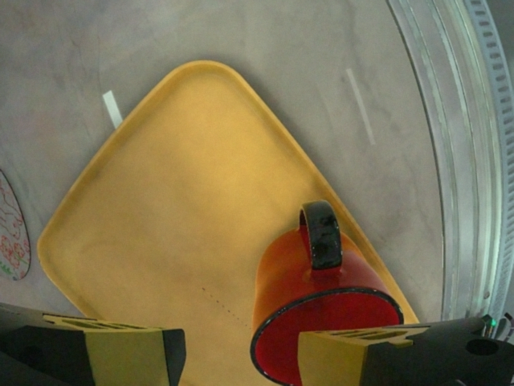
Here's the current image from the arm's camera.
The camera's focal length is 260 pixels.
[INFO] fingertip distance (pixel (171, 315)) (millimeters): 164
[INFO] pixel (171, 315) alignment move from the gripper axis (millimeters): left 75 and down 44
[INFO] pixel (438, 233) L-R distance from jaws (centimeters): right 17.8
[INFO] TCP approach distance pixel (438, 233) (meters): 0.114
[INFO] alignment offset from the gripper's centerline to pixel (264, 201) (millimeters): right 12 and up 62
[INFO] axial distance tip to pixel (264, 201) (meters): 0.095
